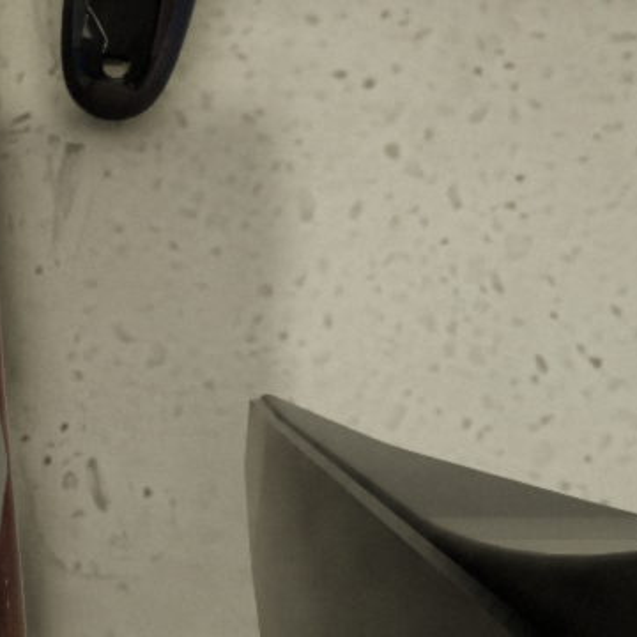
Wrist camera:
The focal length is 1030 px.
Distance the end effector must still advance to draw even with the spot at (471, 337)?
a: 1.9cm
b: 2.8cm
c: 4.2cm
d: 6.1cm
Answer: d: 6.1cm
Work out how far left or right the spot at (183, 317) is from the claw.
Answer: 0.8cm right.
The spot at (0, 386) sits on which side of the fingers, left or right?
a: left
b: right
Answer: a: left
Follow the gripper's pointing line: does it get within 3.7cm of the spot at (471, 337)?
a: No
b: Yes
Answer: a: No
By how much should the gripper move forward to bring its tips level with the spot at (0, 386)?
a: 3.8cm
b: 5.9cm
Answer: b: 5.9cm
